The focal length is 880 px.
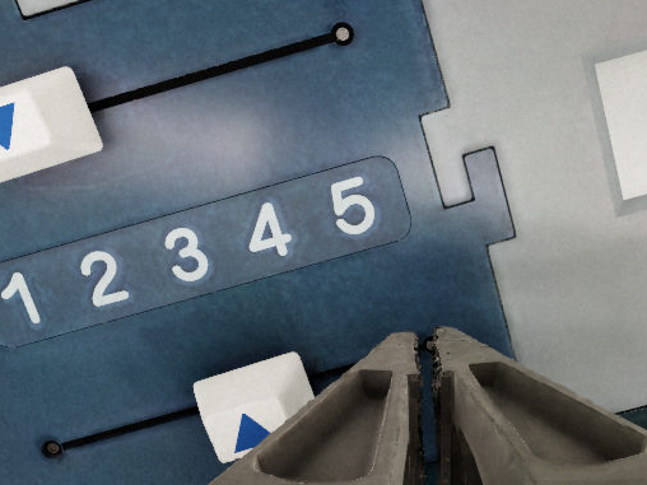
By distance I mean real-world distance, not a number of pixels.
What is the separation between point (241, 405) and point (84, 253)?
0.126ft

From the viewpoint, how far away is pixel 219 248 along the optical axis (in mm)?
153

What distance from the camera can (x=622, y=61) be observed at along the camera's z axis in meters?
0.144

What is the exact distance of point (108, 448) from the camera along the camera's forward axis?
0.162 m

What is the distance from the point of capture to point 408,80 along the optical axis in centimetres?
14.5

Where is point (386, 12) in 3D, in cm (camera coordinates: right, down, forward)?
(1.0, -3.7, 14.3)

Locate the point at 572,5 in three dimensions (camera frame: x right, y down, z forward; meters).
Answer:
(0.040, -0.038, 0.141)

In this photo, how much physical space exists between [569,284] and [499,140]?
0.093 ft

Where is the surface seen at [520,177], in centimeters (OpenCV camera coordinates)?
(3.3, -1.1, 14.8)

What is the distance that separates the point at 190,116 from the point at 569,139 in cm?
6.3

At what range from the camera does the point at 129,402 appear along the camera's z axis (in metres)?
0.160

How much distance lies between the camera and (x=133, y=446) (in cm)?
16.2

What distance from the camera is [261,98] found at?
147 mm

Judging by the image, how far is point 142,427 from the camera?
0.532 feet

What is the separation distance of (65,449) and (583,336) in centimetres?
9.6

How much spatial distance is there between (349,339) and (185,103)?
4.9 centimetres

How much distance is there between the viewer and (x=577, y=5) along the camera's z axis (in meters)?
0.141

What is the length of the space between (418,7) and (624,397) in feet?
0.256
